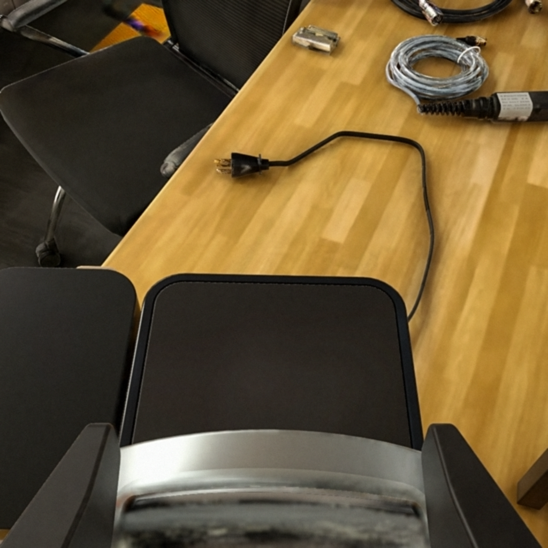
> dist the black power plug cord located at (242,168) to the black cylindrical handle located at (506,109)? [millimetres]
358 millimetres
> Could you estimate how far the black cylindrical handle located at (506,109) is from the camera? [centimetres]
Around 83.2 centimetres.
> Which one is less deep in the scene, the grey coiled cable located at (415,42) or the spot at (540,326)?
Looks like the spot at (540,326).
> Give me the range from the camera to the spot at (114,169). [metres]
Depth: 1.129 metres.
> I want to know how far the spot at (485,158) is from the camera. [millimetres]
It's roughly 812 millimetres from the lens.
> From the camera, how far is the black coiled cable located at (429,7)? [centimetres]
That's 98.5 centimetres.
